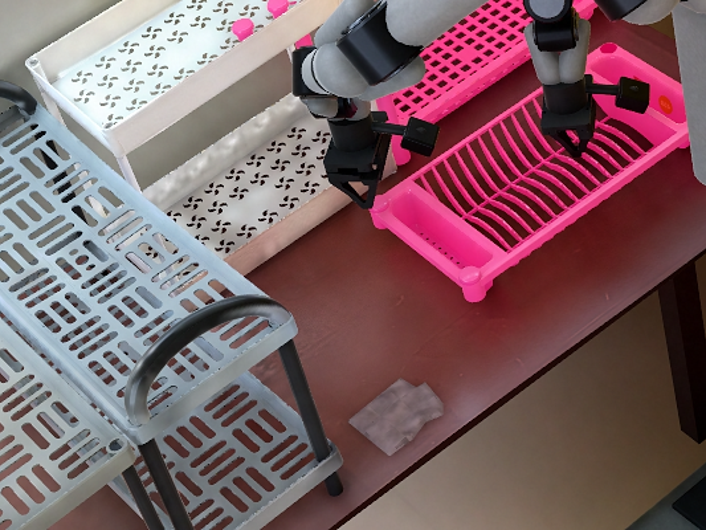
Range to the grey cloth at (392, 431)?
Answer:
approx. 2.26 m
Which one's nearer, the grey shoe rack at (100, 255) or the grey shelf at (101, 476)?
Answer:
the grey shelf
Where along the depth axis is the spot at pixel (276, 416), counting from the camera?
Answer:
approx. 2.24 m
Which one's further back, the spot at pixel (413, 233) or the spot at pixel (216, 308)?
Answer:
the spot at pixel (413, 233)
